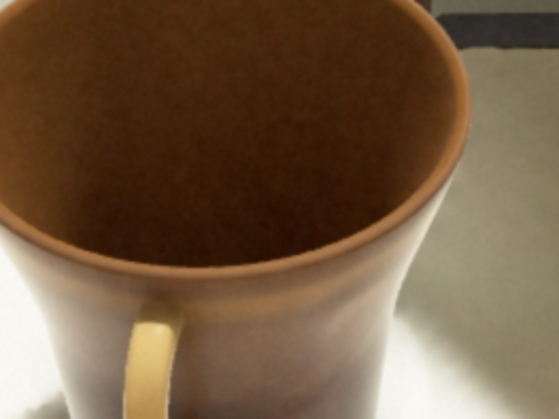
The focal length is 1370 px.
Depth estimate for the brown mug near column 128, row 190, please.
Approx. 28.8 cm
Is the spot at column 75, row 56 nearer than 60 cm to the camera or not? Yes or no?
Yes
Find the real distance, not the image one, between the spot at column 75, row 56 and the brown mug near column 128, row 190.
Approx. 3.4 cm
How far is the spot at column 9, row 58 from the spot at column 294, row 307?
Approx. 7.7 cm
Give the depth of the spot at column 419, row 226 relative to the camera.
Approx. 22.3 cm
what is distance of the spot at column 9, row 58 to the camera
Approx. 25.4 cm
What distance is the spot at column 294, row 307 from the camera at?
Approx. 21.7 cm
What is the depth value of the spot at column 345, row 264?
Approx. 21.2 cm
